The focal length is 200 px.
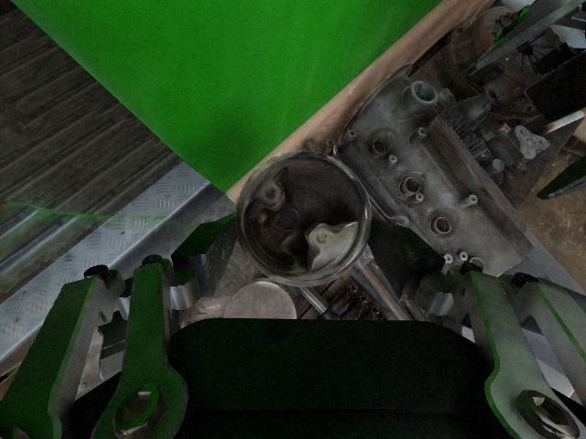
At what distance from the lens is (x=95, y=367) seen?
24.1cm

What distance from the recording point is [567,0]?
11.0 centimetres

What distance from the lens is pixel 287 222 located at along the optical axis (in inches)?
6.58

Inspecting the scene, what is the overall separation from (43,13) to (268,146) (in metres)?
0.171

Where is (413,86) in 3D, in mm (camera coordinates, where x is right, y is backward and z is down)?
(154, -259, -171)

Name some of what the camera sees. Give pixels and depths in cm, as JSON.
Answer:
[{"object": "piston", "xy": [302, 244], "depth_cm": 16.7}]

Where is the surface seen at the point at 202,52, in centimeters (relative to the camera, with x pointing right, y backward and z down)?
(-4.3, -9.7, -8.0)

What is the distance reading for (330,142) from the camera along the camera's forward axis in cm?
31.8

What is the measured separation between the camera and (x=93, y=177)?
0.421m

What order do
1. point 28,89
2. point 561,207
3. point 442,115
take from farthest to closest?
point 561,207, point 28,89, point 442,115

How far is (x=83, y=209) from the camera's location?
40.5cm

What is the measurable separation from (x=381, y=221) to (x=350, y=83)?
0.766 feet

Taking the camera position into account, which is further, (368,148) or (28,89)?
(28,89)

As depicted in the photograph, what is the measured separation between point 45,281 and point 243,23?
52.4 cm

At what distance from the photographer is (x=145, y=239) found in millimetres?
386

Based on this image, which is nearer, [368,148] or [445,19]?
[368,148]

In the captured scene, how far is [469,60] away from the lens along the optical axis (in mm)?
349

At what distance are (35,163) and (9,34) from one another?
0.349m
